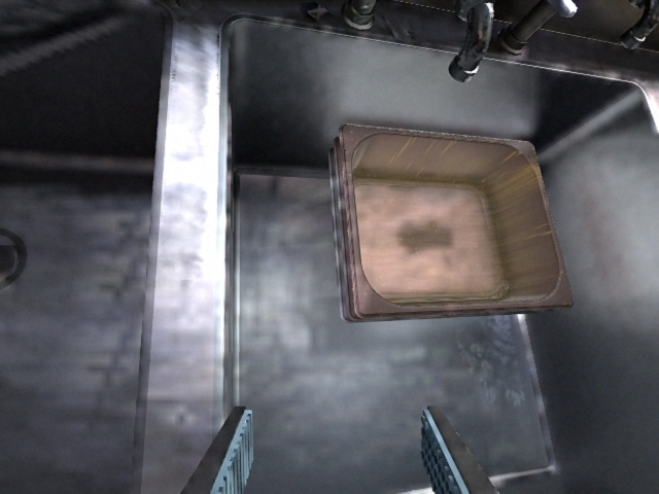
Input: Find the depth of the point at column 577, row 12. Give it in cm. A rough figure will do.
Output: 42 cm
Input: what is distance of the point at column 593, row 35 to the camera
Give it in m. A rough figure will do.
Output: 0.46 m
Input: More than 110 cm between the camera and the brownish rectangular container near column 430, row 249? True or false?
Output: false
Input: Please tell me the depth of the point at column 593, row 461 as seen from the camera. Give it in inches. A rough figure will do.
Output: 20 in
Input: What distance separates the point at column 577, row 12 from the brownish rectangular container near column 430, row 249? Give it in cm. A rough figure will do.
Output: 34 cm
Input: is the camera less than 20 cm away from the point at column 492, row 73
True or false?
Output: false
